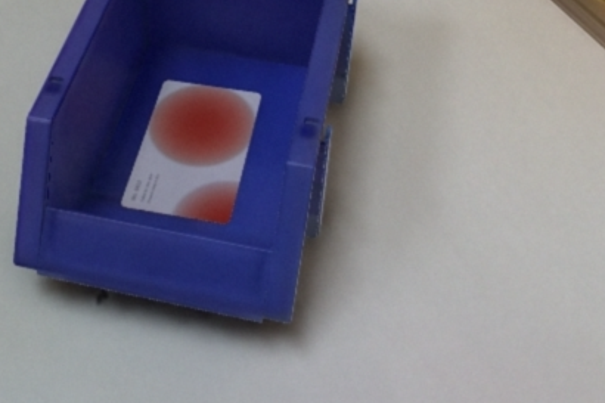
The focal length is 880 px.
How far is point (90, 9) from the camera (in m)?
0.411
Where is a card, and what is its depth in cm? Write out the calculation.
Location: (185, 126)
Edge pixels: (143, 138), (244, 163)
Size in the image = √((244 - 143)² + (163 - 138)²) = 104 px
Physical size ≈ 5.5 cm
Depth = focal length × physical size / size in the image = 880 × 5.5 / 104 = 46.5 cm
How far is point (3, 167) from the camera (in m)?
0.449
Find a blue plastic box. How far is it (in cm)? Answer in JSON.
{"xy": [195, 30], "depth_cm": 48.3}
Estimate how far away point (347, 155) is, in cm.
44.8
